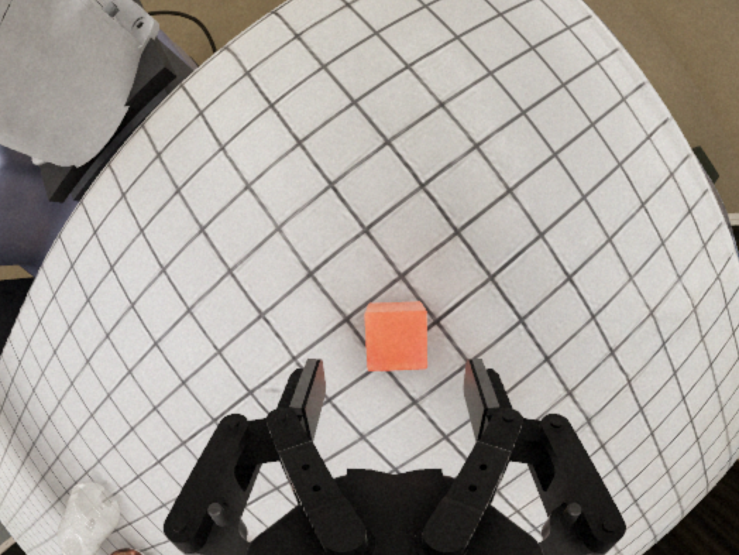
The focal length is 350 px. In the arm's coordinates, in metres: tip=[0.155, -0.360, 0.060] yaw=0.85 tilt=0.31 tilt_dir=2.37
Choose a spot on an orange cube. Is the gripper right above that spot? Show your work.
Orange cube: at (401, 343)
Where the gripper would land: (393, 355)
Offset right in the image: about 0.004 m
Offset up in the image: about 0.008 m
Image right, in the arm's axes = (cos(yaw), sin(yaw)) = (cos(0.85), sin(0.85)) = (0.660, 0.751)
Image up, in the arm's axes = (-sin(yaw), cos(yaw)) = (-0.751, 0.660)
Move = offset right * image right + offset up * image up = 0.004 * (0.660, 0.751) + 0.008 * (-0.751, 0.660) = (-0.003, 0.008) m
Target = tip + move = (0.155, -0.360) + (-0.003, 0.008) = (0.152, -0.352) m
Length of the move = sqrt((-0.003)^2 + 0.008^2) = 0.009 m
Lined up (within 0.02 m)? 0.009 < 0.02, so yes
